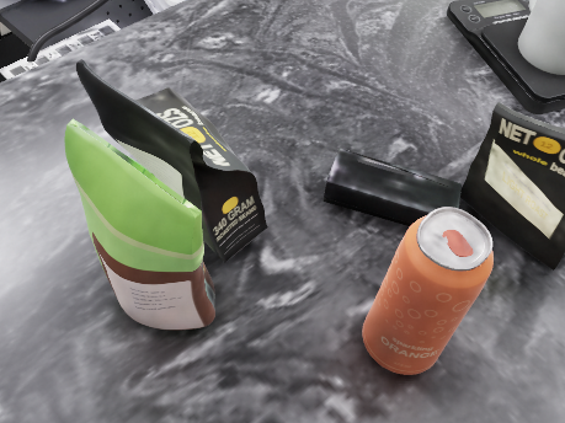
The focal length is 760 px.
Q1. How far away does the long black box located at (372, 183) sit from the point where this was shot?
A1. 73.0 cm

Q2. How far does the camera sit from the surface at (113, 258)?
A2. 53.8 cm

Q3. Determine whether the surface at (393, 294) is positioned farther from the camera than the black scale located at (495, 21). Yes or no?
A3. no

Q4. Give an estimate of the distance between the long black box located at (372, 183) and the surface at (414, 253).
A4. 19.7 cm

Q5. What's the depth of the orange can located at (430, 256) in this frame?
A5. 52.8 cm

